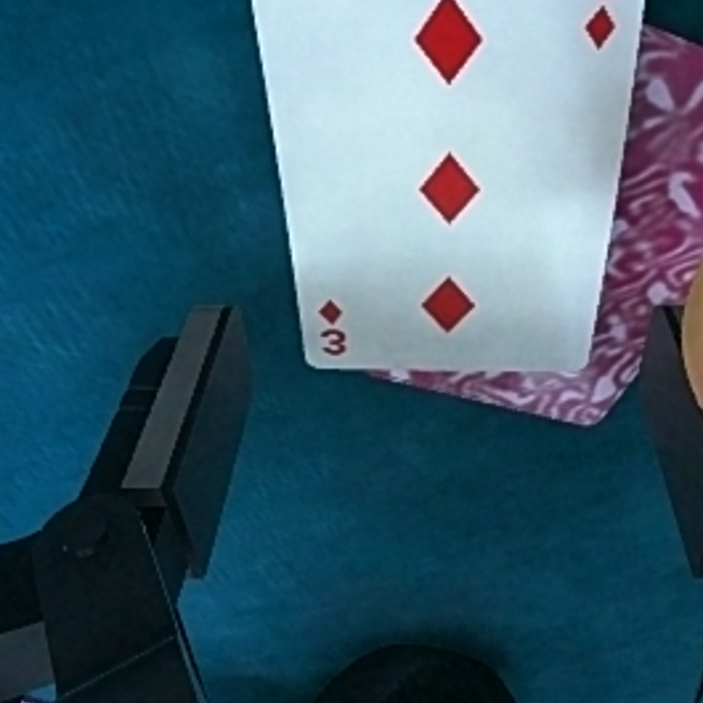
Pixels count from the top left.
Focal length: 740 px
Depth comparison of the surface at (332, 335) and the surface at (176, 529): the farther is the surface at (332, 335).
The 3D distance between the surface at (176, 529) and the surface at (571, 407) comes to 9.3 centimeters.
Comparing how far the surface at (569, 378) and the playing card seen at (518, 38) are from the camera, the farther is the surface at (569, 378).
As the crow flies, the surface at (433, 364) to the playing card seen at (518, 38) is 6.9 centimeters.
